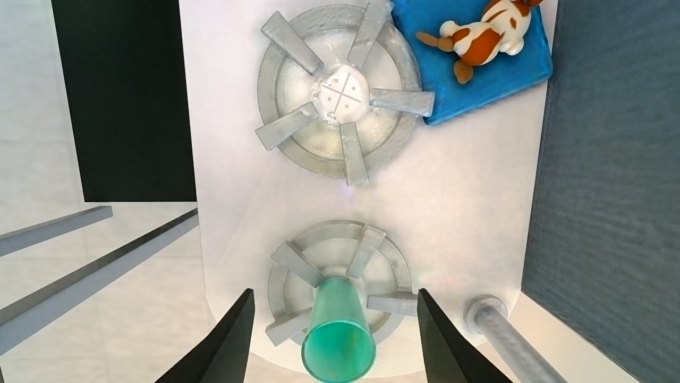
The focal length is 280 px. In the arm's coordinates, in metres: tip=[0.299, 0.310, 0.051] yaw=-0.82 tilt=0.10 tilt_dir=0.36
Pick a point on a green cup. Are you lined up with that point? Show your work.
Green cup: pixel (338, 325)
Spot straight below the gripper: (332, 218)
Gap right in the image ~ 0.004 m
Gap up in the image ~ -0.084 m
Image right, in the arm's axes = (cos(yaw), sin(yaw)) = (cos(-0.82), sin(-0.82)) = (0.682, -0.731)
Image up, in the arm's axes = (-sin(yaw), cos(yaw)) = (0.731, 0.682)
Move = gap right * image right + gap up * image up = 0.004 * (0.682, -0.731) + (-0.084) * (0.731, 0.682) = (-0.059, -0.060) m
Goal = tip + move = (0.299, 0.310) + (-0.059, -0.060) = (0.240, 0.250) m
Length of the move = sqrt((-0.059)**2 + (-0.060)**2) = 0.084 m
Lined up (within 0.02 m)? 0.084 >= 0.02, so no
